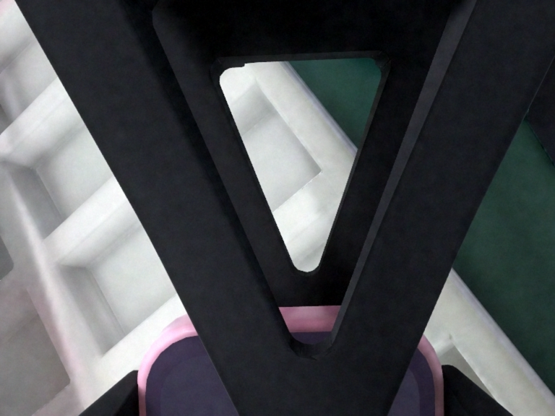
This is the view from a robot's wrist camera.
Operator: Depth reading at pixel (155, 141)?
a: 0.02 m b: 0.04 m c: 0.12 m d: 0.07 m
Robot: d
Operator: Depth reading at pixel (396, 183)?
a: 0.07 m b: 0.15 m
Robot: a
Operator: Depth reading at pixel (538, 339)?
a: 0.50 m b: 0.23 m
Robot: b
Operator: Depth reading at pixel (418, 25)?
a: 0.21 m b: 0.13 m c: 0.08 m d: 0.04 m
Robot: b
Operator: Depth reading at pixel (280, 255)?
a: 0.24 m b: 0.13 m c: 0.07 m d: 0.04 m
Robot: b
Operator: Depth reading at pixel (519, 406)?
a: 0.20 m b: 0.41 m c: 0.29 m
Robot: a
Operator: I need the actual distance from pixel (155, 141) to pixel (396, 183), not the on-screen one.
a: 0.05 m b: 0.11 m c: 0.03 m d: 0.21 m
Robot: c
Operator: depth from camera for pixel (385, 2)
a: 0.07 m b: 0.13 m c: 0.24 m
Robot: b
